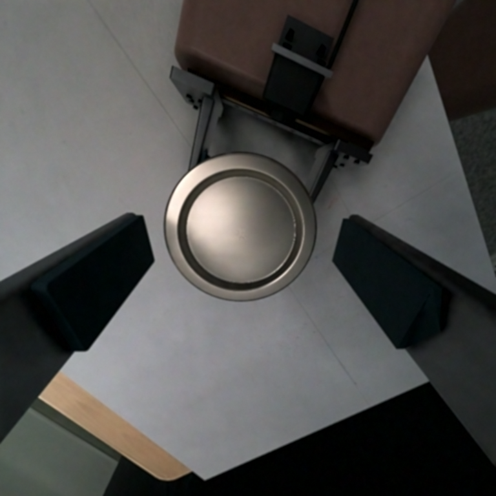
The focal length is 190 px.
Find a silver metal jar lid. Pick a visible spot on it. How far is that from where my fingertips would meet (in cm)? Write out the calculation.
Where the fingertips would meet: pixel (243, 239), depth ≈ 8.2 cm
Silver metal jar lid: pixel (240, 254), depth ≈ 9.6 cm
Forward = object depth − fingertip depth = 9.6 − 8.2 = 1.4 cm
Right of the fingertips ≈ -0.2 cm
Down from the fingertips ≈ 0.7 cm
Distance = √(forward² + right² + down²) = √(1.4² + (-0.2)² + 0.7²) = 1.6 cm
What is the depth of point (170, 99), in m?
0.162
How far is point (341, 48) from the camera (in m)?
0.106
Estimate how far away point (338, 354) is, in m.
0.251
